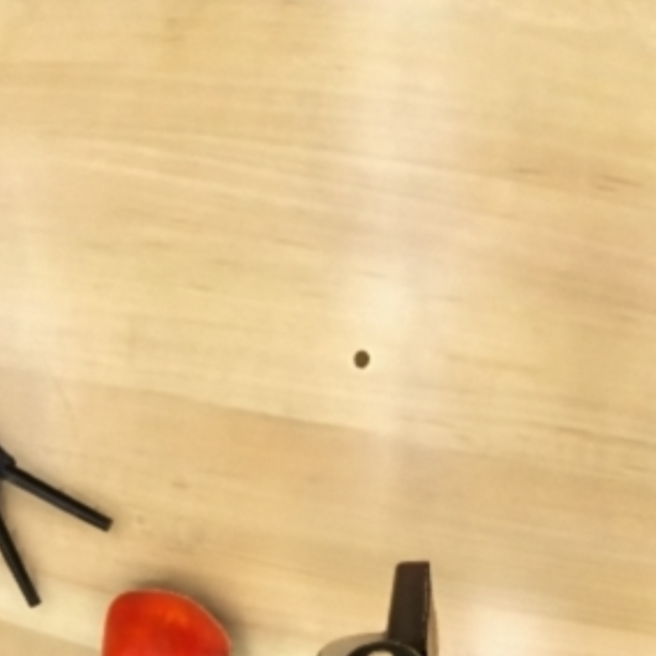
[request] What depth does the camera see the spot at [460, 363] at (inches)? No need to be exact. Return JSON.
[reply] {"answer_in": 9}
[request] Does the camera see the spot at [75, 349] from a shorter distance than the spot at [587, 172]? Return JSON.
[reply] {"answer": false}
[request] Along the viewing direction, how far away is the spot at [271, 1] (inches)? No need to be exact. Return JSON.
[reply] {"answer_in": 9}
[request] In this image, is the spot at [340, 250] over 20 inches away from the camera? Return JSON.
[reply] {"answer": false}
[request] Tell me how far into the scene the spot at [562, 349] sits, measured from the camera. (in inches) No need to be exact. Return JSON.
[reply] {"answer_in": 8}
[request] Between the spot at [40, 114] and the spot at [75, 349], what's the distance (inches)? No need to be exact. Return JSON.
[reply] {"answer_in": 3}
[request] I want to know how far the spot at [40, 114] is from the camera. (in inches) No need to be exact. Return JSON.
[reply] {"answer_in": 9}
